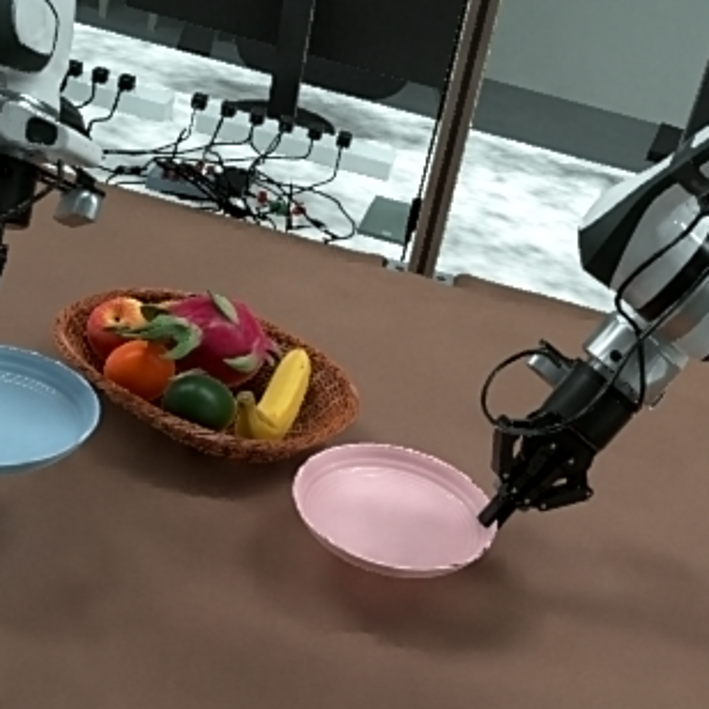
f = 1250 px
distance camera the point at (159, 592)
Report lengths in metres. Answer: Approximately 1.13 m.
From the camera, how far is the yellow banana near (261, 417) in metres? Answer: About 1.28 m.
Can you tell if the pink dragon fruit near (194, 337) is more than 2.2 m away from the camera? Answer: no
How far off is the blue plate near (12, 397) from whoever took this picture in metres? Answer: 1.18 m or so.
At what distance from the camera does the pink plate near (394, 532) appear in metres? Answer: Close to 1.19 m.
